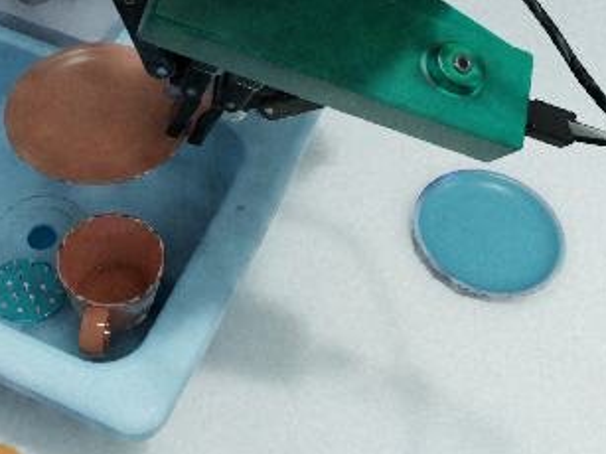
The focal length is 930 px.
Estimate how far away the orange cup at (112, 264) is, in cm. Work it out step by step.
True span ≈ 6.5 cm
Edges: (98, 215), (130, 328)
Span in the image = √((130 − 98)² + (328 − 215)²) = 117 px
Distance from the camera = focal length × true span ÷ span in the image = 930 × 6.5 ÷ 117 = 51.7 cm
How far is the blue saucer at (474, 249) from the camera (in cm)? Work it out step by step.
True span ≈ 9.9 cm
Edges: (418, 197), (560, 268)
Span in the image = √((560 − 418)² + (268 − 197)²) = 159 px
Distance from the camera = focal length × true span ÷ span in the image = 930 × 9.9 ÷ 159 = 57.9 cm
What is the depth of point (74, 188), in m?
0.587
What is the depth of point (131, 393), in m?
0.437
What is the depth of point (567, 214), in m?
0.636
